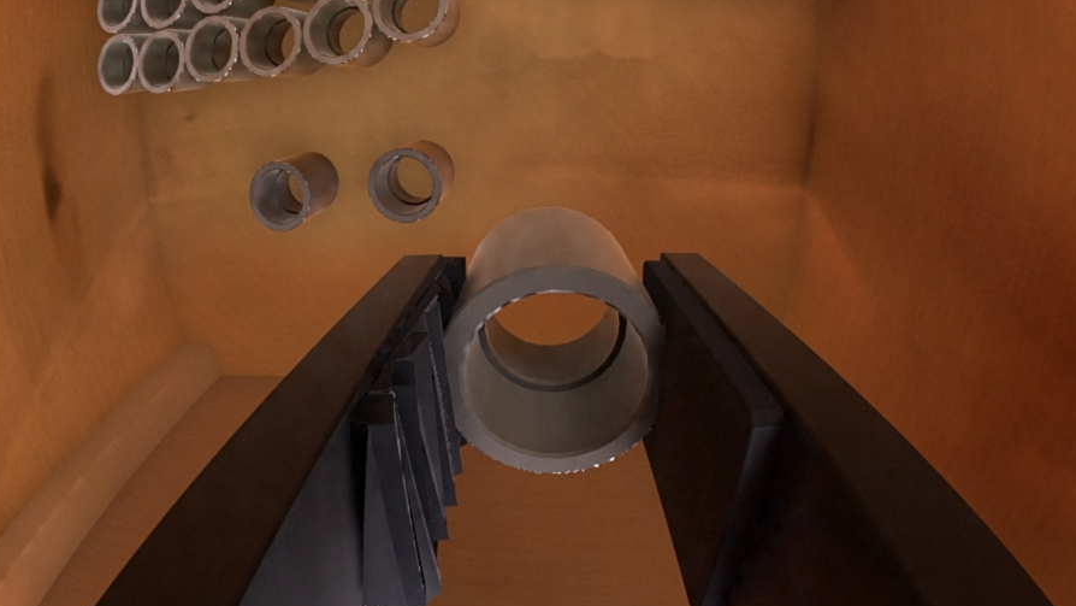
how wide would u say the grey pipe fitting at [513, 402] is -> 2.8 cm
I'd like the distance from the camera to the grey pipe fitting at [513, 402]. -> 8.3 cm
